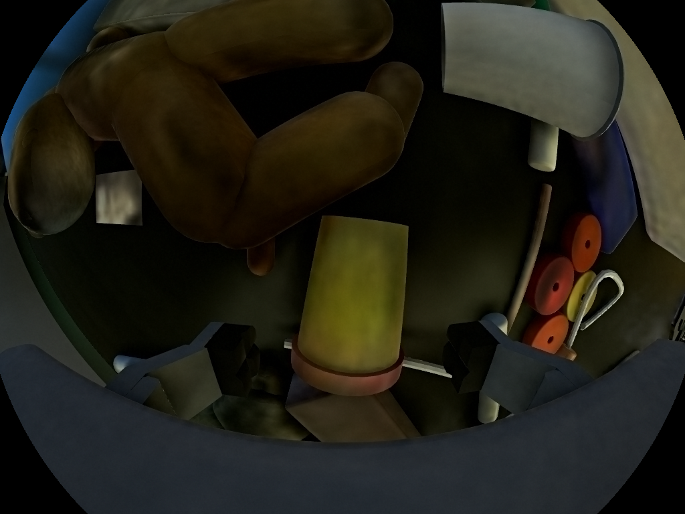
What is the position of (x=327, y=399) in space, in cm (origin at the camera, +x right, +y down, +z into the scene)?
(-0.7, 6.4, 10.0)

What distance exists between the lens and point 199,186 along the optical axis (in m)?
0.06

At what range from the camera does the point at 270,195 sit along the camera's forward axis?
0.232ft

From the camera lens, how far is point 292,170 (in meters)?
0.07

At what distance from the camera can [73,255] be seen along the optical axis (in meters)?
0.11

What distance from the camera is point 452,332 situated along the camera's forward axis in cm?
7.1

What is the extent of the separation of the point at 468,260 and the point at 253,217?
0.10m

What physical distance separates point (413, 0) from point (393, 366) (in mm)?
174

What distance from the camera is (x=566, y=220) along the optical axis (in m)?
0.10

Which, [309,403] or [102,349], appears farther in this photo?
[102,349]

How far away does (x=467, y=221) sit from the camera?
0.352ft

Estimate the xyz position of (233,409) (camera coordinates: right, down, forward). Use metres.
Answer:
(-0.058, 0.082, 0.108)

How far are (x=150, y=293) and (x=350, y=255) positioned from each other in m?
0.13

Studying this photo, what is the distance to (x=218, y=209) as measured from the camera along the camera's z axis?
0.07 meters

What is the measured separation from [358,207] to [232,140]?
0.06 m

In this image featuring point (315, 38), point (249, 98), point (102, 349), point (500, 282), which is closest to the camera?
point (315, 38)

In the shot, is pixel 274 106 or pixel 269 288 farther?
pixel 269 288

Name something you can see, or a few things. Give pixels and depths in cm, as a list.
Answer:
- yellow tapered cylinder [350,363]: 7.7 cm
- orange disc [580,245]: 9.8 cm
- white cup [556,75]: 4.3 cm
- brown plush toy [255,176]: 6.8 cm
- wooden stick [542,201]: 9.9 cm
